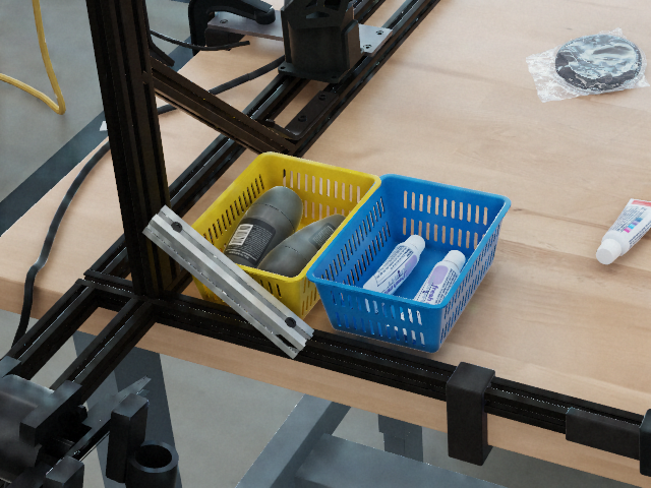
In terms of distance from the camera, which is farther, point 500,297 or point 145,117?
point 500,297

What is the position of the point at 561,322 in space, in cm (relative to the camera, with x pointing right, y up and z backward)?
(18.3, -6.1, -121.3)

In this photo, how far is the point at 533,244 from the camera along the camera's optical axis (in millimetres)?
1297

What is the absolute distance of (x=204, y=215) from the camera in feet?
4.132

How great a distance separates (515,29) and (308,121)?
11.17 inches

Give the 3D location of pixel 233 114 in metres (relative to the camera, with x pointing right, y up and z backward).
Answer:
(-0.076, 0.107, -1.290)

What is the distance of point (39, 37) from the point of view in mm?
3039

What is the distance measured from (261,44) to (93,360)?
52.6 centimetres

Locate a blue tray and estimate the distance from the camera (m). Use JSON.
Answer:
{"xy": [449, 310], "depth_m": 1.177}

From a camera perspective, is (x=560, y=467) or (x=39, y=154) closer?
(x=560, y=467)

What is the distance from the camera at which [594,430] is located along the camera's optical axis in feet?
3.570

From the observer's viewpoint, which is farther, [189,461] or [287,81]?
[189,461]

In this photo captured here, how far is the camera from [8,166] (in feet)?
9.922

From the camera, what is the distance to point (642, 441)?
3.440ft

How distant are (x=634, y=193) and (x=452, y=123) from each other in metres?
0.197

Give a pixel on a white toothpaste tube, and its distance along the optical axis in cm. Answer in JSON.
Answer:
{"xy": [631, 234], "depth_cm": 127.0}

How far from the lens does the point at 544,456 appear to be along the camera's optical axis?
3.749ft

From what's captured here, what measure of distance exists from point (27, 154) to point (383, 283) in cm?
194.1

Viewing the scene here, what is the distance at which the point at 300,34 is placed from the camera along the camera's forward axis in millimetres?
1469
